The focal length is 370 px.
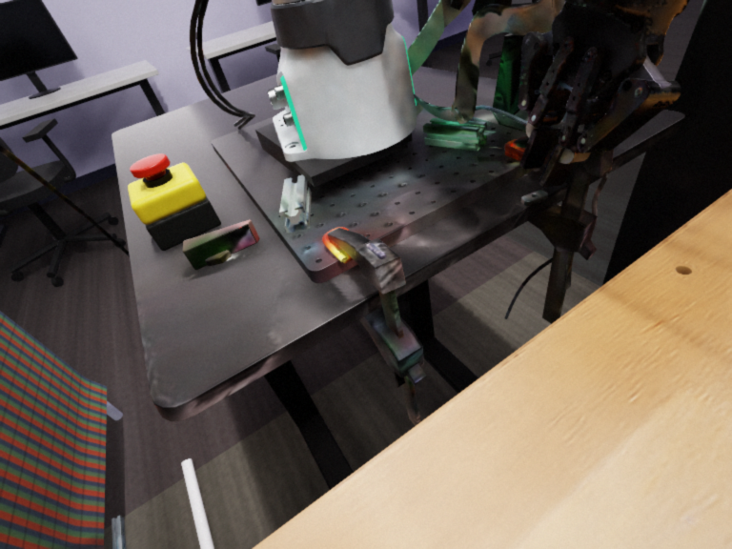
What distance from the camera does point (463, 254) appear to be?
0.342 metres

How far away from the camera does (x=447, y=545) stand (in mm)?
159

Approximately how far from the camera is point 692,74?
674 mm

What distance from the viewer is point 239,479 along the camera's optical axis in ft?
3.492

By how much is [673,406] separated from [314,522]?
183 millimetres

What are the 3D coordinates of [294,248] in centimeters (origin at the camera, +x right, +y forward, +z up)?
(-6.8, 35.5, 2.5)

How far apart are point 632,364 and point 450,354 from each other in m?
0.944

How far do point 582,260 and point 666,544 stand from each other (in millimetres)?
1478

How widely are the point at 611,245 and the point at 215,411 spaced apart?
1.589m

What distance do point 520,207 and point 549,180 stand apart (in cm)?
4.0

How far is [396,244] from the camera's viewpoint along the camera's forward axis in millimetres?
350

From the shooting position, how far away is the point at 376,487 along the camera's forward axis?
0.181 m

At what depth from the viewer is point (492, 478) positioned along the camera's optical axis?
0.572 feet

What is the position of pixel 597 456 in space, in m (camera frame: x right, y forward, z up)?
(0.107, 0.173, -0.084)

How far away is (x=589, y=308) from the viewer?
23.4cm

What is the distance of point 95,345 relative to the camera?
1.618 metres

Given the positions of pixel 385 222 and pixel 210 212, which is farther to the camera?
pixel 210 212

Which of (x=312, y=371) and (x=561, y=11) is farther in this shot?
(x=312, y=371)

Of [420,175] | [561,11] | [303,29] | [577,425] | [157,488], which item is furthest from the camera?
[157,488]

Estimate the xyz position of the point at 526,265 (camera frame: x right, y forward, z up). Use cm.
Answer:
(63.4, 146.9, 3.6)

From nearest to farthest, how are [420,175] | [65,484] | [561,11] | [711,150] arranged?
[561,11]
[420,175]
[711,150]
[65,484]

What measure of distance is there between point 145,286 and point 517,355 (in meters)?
0.354

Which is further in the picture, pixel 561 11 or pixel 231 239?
pixel 231 239
